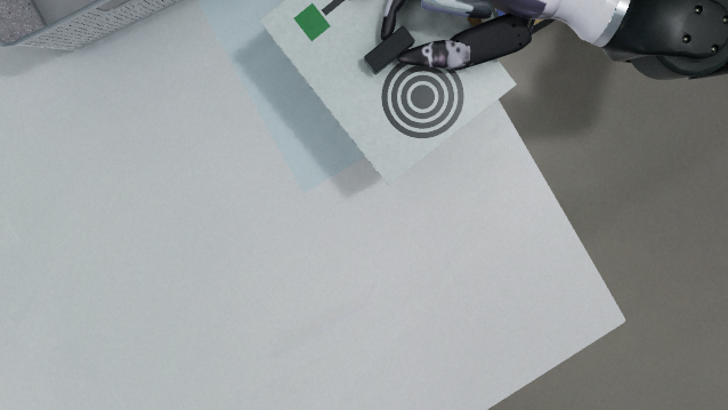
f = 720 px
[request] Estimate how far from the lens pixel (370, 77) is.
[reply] Approximately 599 millimeters.
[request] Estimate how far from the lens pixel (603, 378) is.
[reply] Approximately 1515 millimeters.
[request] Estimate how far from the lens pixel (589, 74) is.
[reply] Approximately 1470 millimeters.
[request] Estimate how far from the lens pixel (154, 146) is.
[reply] Approximately 737 millimeters.
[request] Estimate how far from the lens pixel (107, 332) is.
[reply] Approximately 752 millimeters.
